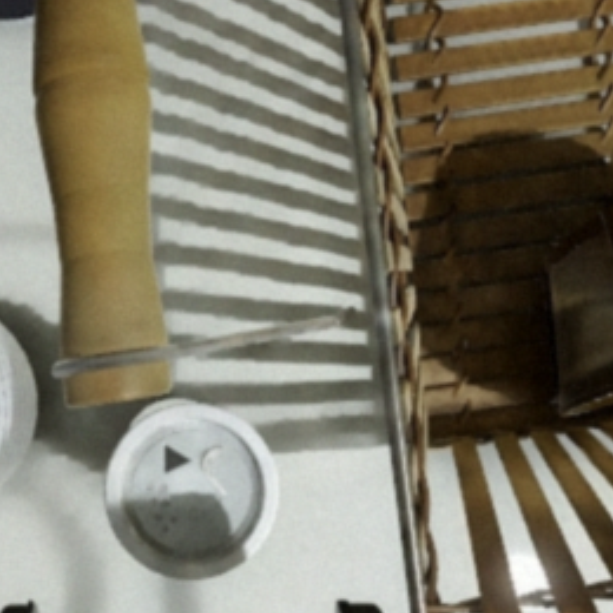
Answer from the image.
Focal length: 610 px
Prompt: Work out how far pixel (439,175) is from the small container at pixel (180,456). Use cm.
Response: Between pixel (439,175) and the small container at pixel (180,456), the distance is 16 cm.

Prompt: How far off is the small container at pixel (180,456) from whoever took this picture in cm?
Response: The picture puts the small container at pixel (180,456) at a depth of 14 cm.

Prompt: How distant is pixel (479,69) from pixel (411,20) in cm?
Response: distance from pixel (411,20) to pixel (479,69) is roughly 3 cm

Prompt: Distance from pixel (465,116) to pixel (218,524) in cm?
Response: The distance from pixel (218,524) to pixel (465,116) is 19 cm.

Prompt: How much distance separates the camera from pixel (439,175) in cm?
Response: Pixel (439,175) sits 25 cm from the camera.

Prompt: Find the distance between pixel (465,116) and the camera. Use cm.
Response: Pixel (465,116) appears at a camera distance of 27 cm.

